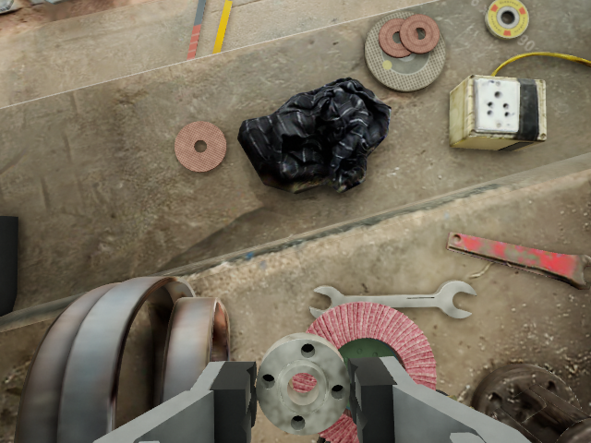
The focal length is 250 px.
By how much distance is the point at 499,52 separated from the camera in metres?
0.321

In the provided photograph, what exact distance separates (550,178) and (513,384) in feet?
0.712

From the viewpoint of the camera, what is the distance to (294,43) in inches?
12.51

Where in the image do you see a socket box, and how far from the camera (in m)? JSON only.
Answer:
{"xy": [476, 121], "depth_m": 0.271}

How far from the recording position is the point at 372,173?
30.9 centimetres

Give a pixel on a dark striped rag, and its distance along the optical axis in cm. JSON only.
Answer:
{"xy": [331, 153], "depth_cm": 26.8}

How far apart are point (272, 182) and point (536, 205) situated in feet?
0.927

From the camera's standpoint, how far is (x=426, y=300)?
252 mm

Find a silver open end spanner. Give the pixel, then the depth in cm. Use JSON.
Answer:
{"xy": [442, 295], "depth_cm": 25.2}

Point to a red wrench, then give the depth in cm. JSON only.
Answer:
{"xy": [573, 277], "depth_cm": 25.9}

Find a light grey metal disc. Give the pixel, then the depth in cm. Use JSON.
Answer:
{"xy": [278, 366], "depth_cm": 7.9}

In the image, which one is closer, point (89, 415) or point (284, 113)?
point (89, 415)

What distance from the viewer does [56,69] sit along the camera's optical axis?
450 mm

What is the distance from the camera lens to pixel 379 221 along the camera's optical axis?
266 mm

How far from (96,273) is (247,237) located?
0.186 meters

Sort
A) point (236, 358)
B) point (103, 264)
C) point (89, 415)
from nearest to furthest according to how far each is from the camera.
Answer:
point (89, 415) → point (236, 358) → point (103, 264)

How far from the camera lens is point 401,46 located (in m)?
0.309

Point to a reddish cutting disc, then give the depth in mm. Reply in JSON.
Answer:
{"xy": [216, 146], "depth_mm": 305}

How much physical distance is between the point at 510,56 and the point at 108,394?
0.518 metres

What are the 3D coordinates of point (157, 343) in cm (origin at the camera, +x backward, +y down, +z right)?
(-24.5, 12.1, -13.7)

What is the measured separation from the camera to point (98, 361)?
129mm

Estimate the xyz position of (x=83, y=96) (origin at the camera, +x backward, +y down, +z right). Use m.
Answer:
(-0.310, -0.157, -0.265)

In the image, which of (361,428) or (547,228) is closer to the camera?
(361,428)
